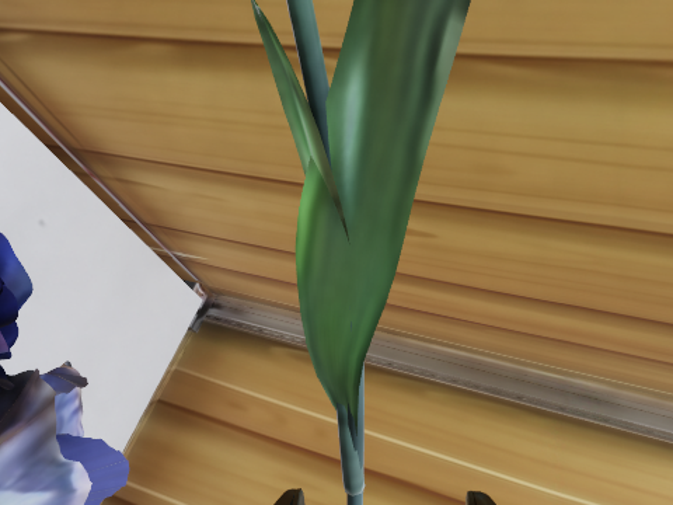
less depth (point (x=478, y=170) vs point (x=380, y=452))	Point (x=478, y=170).
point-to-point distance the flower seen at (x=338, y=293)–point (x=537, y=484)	0.515 m.
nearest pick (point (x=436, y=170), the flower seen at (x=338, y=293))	The flower seen at (x=338, y=293).
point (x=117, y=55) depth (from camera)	0.296 m.
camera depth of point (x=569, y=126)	0.223 m.
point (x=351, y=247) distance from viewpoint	0.083 m.
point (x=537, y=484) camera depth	0.484 m.
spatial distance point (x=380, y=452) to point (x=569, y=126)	0.441 m.
